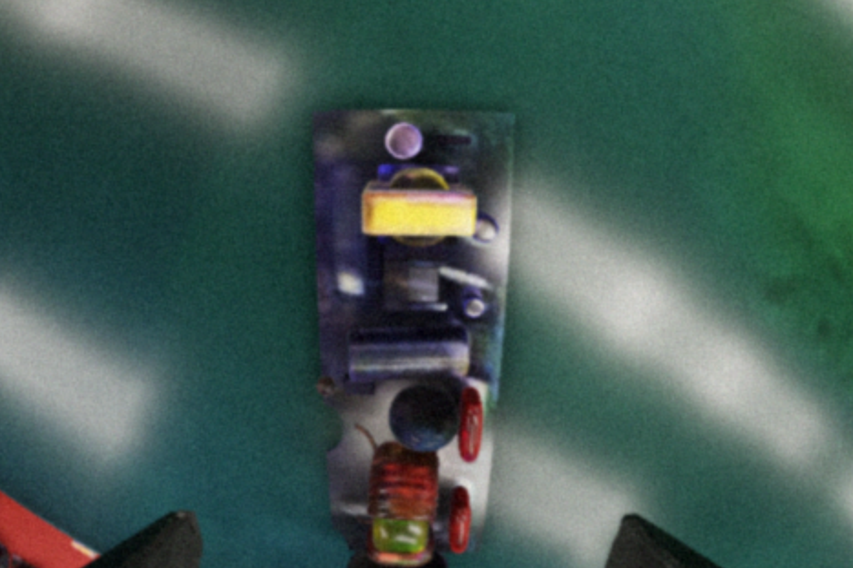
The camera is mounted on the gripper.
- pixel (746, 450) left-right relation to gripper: right
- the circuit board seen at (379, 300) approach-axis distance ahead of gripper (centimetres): 10
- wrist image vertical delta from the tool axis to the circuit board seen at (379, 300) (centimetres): 1 up
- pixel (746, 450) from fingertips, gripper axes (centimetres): 15 right, 6 down and 10 forward
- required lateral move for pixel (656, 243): right
